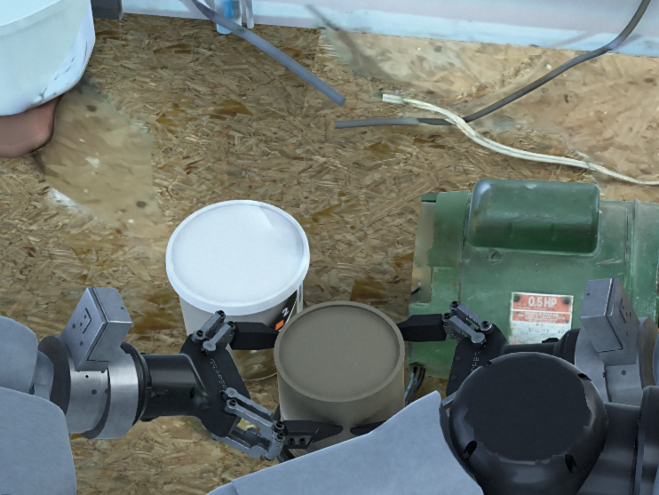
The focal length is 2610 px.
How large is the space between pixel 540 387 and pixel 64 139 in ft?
3.372

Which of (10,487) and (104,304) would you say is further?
(104,304)

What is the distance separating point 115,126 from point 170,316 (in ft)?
0.842

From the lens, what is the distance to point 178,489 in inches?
90.57

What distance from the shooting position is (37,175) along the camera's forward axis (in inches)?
100.69

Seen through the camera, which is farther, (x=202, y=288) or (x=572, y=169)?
(x=572, y=169)

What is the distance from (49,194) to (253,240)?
295 mm

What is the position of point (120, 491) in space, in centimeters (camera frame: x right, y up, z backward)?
(-18.4, -21.4, -230.1)

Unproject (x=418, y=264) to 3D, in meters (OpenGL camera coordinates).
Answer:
(0.077, -0.015, -2.265)

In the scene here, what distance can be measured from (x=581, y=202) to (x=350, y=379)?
27.1 cm

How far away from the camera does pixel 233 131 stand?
258.9 cm

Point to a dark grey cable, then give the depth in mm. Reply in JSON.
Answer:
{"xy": [622, 36], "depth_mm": 2565}

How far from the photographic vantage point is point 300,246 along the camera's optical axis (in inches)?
91.57

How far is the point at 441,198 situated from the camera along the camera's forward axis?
2301 millimetres

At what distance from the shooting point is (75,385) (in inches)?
77.83

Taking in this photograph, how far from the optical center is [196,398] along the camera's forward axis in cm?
204.9

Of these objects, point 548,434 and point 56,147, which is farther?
point 56,147

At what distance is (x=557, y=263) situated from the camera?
2.243 meters
